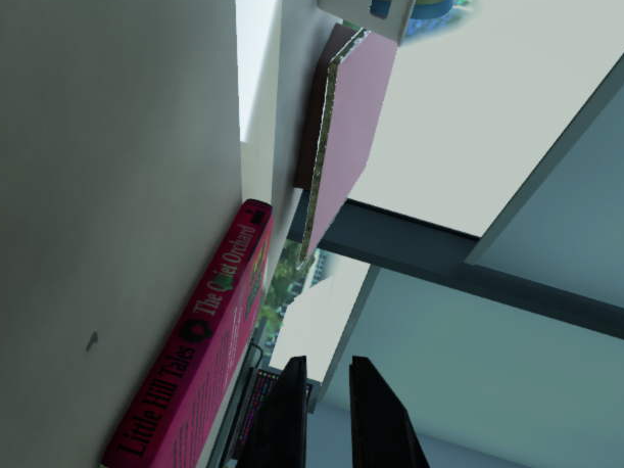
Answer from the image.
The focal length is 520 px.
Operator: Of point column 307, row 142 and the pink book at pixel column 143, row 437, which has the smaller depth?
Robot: The pink book at pixel column 143, row 437.
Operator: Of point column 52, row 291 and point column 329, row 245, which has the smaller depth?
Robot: Point column 52, row 291.
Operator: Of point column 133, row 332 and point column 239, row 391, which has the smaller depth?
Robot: Point column 133, row 332.
